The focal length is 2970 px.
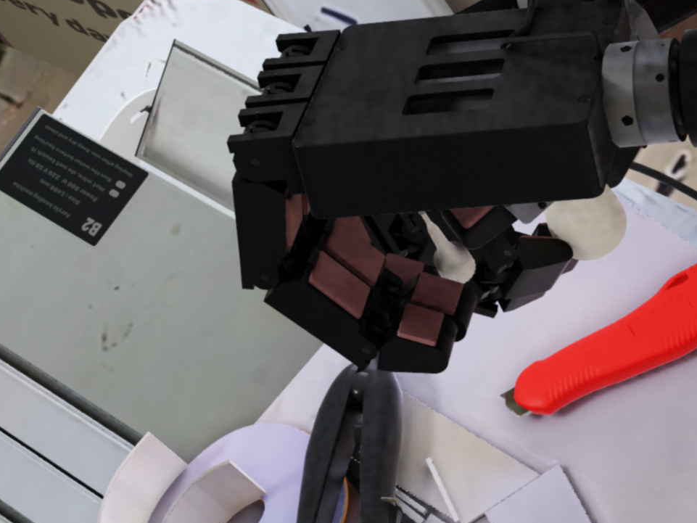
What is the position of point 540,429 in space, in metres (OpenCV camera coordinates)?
(0.114, 0.099, 1.760)

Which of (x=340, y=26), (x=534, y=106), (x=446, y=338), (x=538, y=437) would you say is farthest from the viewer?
(x=340, y=26)

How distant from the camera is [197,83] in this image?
79.20 inches

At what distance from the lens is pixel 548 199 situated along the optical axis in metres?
1.263

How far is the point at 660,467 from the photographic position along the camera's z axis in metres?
1.716

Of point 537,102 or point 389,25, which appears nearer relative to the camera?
point 537,102

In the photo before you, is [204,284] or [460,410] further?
[204,284]

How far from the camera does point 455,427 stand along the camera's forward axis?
177.9cm

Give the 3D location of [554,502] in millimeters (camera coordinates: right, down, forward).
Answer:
(120, 140, 1729)

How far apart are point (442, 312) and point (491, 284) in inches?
5.50

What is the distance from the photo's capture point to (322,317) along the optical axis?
133.3cm

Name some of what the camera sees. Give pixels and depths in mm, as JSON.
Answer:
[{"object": "red utility knife", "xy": [561, 382], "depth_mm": 1747}]

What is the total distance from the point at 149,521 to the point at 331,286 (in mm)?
538

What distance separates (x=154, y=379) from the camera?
74.66 inches

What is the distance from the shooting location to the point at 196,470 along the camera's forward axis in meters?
1.837

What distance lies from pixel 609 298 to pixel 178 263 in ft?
1.005

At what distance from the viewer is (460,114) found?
126.7 centimetres

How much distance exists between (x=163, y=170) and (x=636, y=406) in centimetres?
43.7
